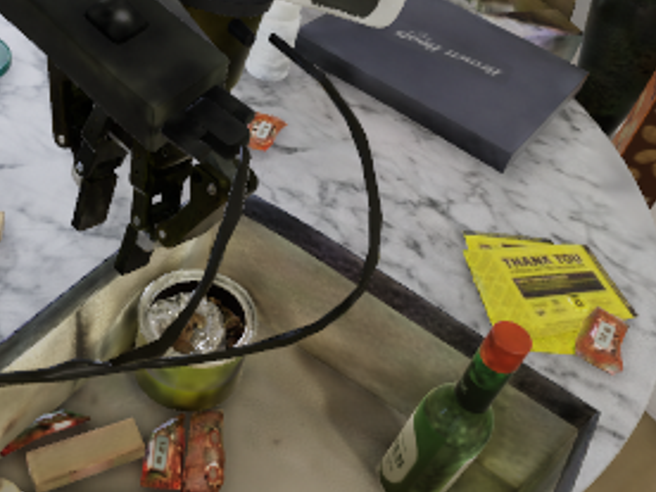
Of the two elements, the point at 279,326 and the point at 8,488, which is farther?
the point at 279,326

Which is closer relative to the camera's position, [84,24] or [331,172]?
[84,24]

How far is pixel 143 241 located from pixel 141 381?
0.572 ft

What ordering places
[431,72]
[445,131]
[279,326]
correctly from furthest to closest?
[431,72] > [445,131] > [279,326]

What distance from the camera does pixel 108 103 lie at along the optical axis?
0.772 ft

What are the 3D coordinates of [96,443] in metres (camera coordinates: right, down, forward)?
(-0.156, 0.133, 0.474)

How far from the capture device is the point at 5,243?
1.966 feet

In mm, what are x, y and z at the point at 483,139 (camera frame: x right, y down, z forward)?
(175, -121, 843)

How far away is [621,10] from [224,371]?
0.83m

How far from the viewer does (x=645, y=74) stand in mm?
1093

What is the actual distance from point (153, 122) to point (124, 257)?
18.7 cm

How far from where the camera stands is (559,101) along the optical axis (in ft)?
3.10

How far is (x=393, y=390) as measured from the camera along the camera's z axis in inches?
22.23

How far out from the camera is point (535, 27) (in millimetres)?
1168

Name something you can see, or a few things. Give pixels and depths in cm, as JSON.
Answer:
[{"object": "yellow card packet", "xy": [521, 286], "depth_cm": 71.4}, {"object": "green bottle", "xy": [407, 476], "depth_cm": 49.3}, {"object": "wooden block", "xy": [108, 443], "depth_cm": 47.7}]

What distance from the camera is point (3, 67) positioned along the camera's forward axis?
2.475 ft

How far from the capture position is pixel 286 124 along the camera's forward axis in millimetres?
813

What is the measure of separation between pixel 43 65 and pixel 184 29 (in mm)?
625
